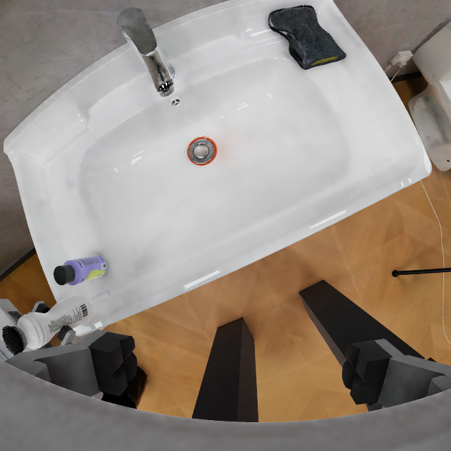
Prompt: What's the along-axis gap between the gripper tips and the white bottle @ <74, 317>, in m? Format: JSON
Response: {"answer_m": 0.172}

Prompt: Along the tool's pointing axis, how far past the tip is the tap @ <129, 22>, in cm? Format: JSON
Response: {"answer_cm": 15.8}

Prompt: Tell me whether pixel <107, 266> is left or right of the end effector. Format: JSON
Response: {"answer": "left"}

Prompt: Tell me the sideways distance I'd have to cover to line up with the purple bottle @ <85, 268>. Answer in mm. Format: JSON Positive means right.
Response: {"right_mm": -270}

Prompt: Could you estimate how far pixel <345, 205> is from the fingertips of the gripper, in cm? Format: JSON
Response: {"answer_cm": 37.4}

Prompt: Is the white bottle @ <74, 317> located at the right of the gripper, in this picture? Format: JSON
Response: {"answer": false}

